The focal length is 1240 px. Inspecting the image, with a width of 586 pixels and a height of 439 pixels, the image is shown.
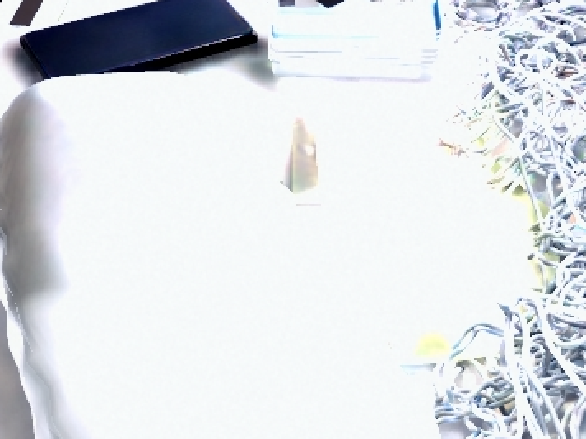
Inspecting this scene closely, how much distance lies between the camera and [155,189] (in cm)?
71.9

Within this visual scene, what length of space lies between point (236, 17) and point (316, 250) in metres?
0.33

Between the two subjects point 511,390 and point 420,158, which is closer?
point 511,390

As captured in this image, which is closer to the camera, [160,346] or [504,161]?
[160,346]

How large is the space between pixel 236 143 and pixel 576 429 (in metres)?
0.27

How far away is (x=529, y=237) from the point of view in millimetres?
784

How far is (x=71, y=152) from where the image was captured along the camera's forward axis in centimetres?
74.9

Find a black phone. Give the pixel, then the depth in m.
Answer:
[204, 10], 0.969 m

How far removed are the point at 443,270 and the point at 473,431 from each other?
0.13 meters

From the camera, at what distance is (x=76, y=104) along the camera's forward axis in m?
0.79

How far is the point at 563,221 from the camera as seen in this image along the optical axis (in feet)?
2.53

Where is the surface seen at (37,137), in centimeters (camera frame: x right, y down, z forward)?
(-15.6, -5.0, 76.2)

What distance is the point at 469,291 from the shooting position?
0.75 metres

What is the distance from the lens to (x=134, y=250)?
0.68 m

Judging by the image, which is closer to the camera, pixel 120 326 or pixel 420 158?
pixel 120 326

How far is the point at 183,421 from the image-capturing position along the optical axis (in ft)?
1.93

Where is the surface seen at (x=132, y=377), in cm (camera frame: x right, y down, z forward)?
(-7.9, 7.7, 61.0)

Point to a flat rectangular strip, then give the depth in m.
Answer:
[23, 17], 0.976 m

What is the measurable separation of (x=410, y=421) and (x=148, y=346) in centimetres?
13.6
